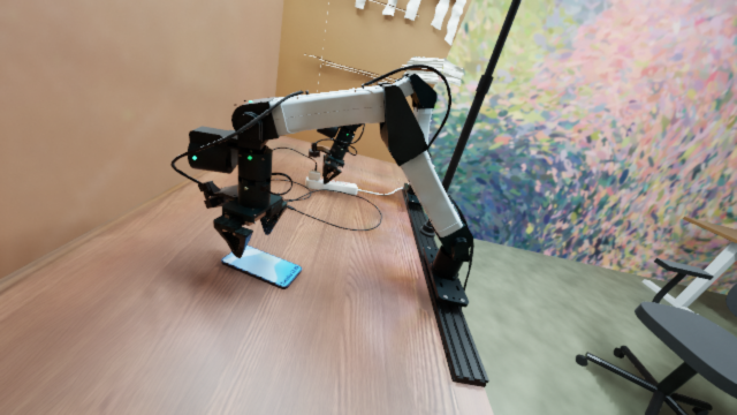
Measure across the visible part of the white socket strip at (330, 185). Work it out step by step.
Physical span ≈ 20.3 cm
Endpoints: (305, 182), (358, 189)
Apparent span = √((358 − 305)² + (189 − 182)²) = 53 px
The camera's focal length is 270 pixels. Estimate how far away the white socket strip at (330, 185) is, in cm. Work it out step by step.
Distance = focal length × physical span ÷ apparent span = 270 × 20.3 ÷ 53 = 103.4 cm
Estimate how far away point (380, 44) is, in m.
1.366
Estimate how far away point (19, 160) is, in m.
0.417
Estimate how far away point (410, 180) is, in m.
0.510
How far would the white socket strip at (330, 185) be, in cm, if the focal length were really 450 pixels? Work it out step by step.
Distance = focal length × physical span ÷ apparent span = 450 × 20.3 ÷ 53 = 172.4 cm
